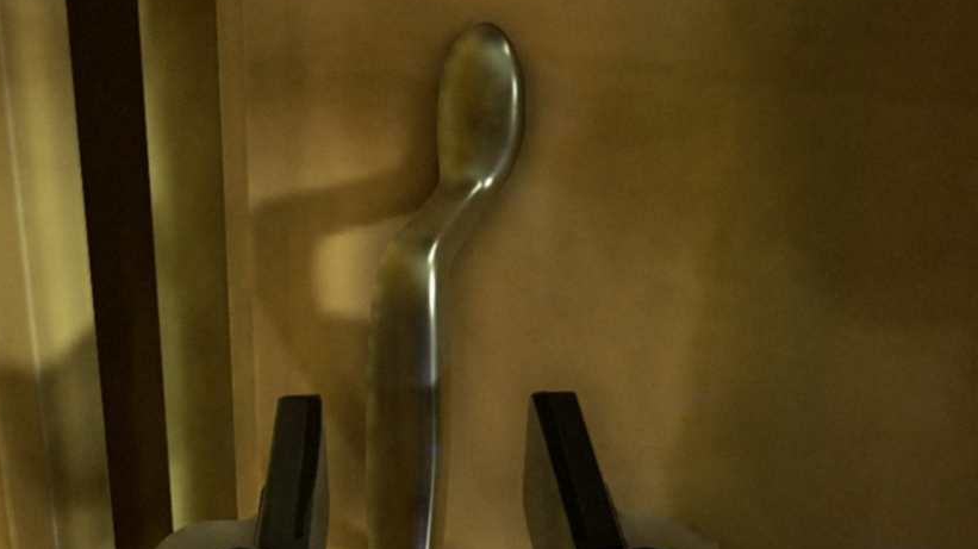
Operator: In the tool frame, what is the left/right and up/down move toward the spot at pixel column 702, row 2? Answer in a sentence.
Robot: The move is 1.5 inches right and 2.4 inches up.
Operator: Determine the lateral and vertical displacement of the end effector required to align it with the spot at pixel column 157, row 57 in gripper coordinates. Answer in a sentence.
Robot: To center the spot at pixel column 157, row 57 on the tool axis, the gripper moves 2.2 inches left and 1.2 inches up.
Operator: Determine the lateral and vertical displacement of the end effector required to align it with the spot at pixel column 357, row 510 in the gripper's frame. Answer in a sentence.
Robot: In the gripper's frame, pointing the fingers straight at the spot at pixel column 357, row 510 calls for a shift of 0.4 inches left and 1.7 inches down.
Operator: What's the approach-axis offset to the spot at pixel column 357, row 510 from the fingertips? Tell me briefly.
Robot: 1.6 inches in the pointing direction.
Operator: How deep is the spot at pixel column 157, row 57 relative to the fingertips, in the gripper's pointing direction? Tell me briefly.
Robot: 4.2 inches.
